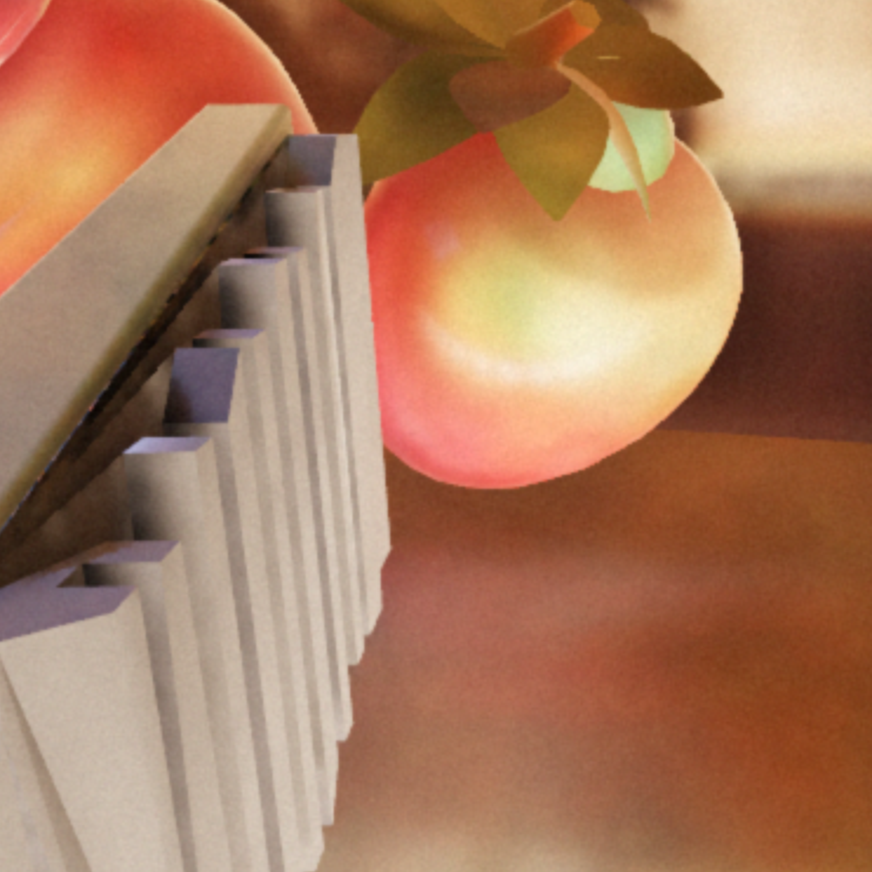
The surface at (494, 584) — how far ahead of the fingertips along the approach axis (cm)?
1.5cm

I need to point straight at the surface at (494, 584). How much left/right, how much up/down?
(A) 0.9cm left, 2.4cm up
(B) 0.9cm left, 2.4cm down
(B)

